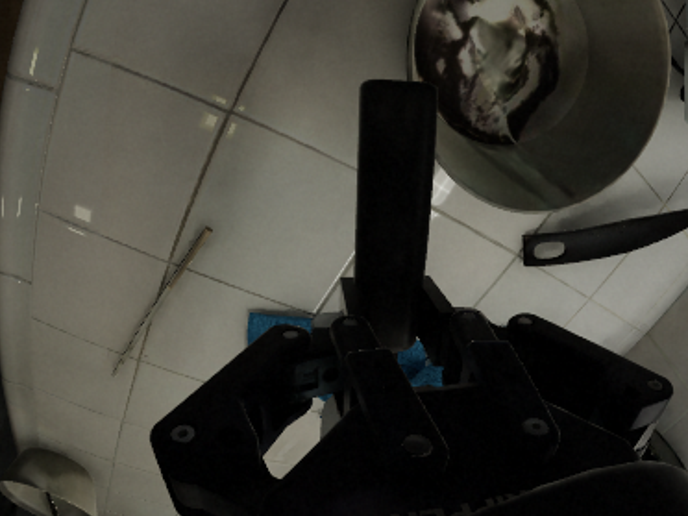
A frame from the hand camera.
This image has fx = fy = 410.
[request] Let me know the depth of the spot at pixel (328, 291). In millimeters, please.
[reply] The photo places the spot at pixel (328, 291) at a depth of 287 millimeters.
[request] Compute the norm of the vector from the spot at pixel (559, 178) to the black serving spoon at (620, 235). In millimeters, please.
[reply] Taking depth into account, the spot at pixel (559, 178) and the black serving spoon at (620, 235) are 108 millimeters apart.
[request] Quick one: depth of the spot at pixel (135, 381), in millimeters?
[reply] The estimated depth of the spot at pixel (135, 381) from the camera is 323 millimeters.
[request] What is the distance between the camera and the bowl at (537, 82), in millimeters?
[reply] In this image, the depth of the bowl at (537, 82) is roughly 211 millimeters.
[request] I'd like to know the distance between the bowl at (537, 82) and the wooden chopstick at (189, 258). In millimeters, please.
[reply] The real-world distance between the bowl at (537, 82) and the wooden chopstick at (189, 258) is approximately 243 millimeters.
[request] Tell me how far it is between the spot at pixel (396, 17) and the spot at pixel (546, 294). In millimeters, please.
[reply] The spot at pixel (546, 294) lies at a distance from the spot at pixel (396, 17) of about 249 millimeters.
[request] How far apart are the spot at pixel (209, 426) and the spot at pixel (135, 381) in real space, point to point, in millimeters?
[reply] The distance separating the spot at pixel (209, 426) and the spot at pixel (135, 381) is roughly 302 millimeters.
